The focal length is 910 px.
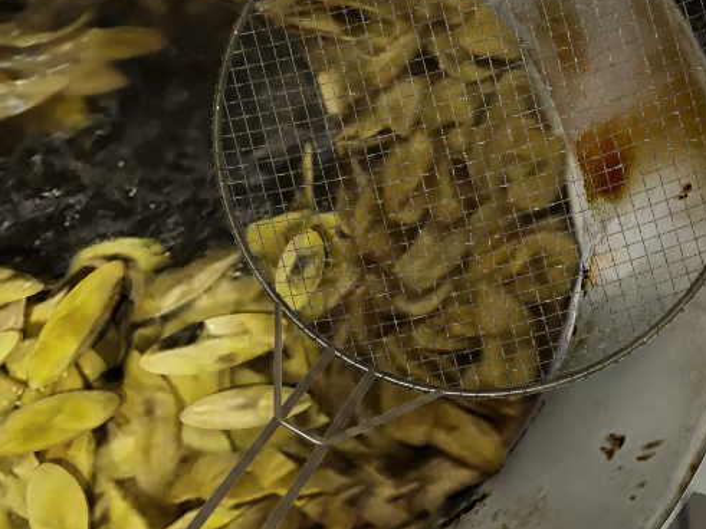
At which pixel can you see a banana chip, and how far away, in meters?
(176, 350), 0.409 meters

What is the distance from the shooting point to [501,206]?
0.48 metres

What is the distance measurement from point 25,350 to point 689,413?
0.958 feet

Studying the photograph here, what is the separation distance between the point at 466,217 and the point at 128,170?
178 mm

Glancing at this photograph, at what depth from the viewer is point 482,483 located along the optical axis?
41.1cm

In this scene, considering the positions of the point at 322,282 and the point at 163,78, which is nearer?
the point at 322,282

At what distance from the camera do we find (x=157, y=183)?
476 millimetres

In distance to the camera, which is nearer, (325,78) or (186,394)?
(186,394)

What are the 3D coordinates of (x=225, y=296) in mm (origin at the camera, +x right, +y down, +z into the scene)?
(-60, 15, 430)

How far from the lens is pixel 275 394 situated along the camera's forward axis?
0.38 meters

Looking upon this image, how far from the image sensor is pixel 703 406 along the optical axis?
0.39m

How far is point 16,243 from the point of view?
44.6 centimetres

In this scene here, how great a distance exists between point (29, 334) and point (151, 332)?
5.2cm

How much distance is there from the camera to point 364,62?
518 millimetres

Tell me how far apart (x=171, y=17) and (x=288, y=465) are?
0.28 meters

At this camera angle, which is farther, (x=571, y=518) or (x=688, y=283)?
(x=688, y=283)

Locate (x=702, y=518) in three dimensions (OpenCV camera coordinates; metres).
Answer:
(0.231, 0.168, 0.587)

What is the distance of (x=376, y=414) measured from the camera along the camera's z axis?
1.347 ft
